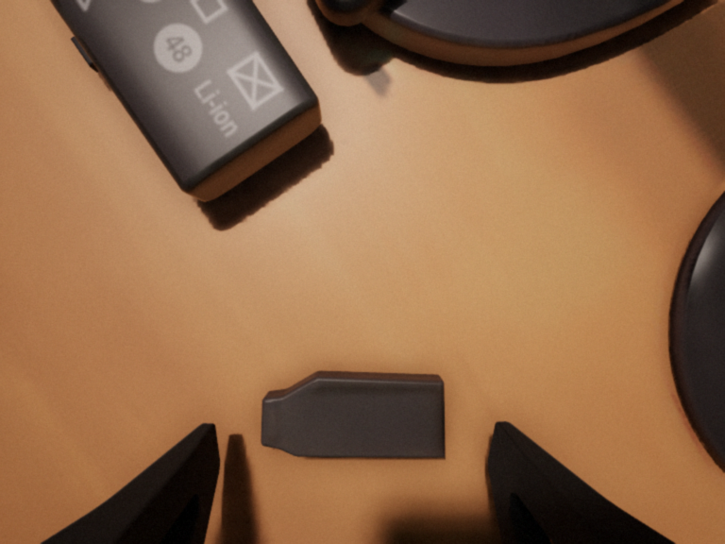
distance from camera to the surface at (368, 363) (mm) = 122
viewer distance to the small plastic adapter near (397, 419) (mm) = 115
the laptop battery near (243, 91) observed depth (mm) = 100
